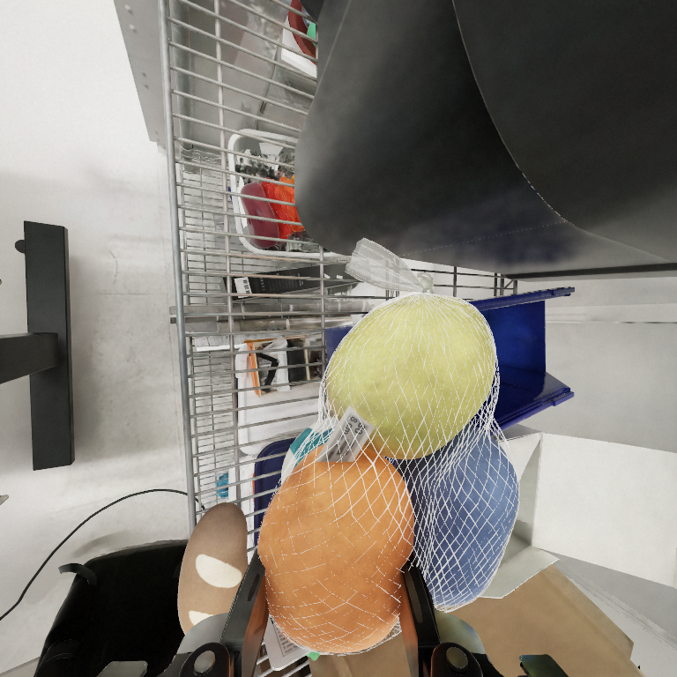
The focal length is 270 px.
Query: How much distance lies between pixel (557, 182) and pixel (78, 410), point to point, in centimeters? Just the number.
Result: 110.9
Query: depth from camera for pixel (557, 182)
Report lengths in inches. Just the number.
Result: 3.0
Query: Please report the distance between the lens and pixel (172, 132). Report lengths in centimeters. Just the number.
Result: 24.3
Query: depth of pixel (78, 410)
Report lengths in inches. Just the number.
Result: 31.1
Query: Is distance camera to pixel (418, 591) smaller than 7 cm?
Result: No.
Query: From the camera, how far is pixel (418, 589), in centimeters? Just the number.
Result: 9.3
